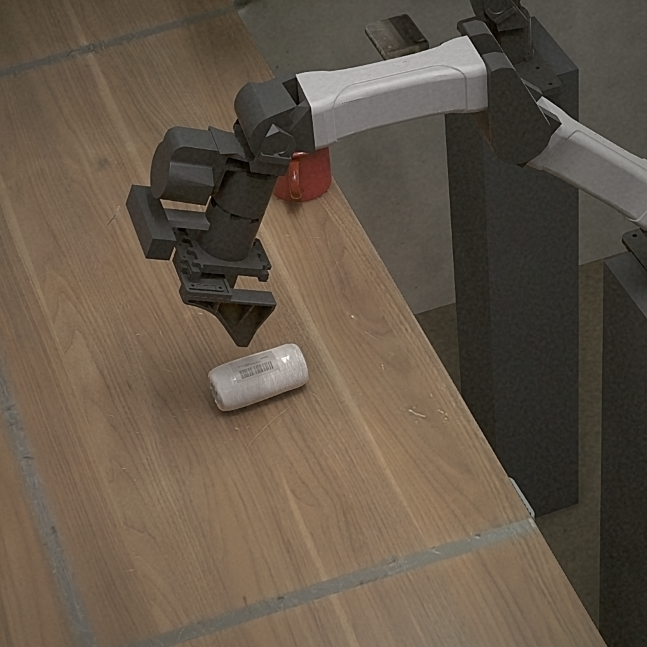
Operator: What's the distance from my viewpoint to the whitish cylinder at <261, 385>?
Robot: Depth: 1.99 metres.
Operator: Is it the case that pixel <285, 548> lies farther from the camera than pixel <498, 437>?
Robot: No
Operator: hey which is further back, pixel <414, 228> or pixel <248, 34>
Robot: Pixel <414, 228> lies farther out.
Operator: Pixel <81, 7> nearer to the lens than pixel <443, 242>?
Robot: Yes
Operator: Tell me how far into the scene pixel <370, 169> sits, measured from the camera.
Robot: About 3.14 metres.
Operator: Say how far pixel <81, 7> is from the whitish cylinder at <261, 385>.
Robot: Looks like 0.88 metres.
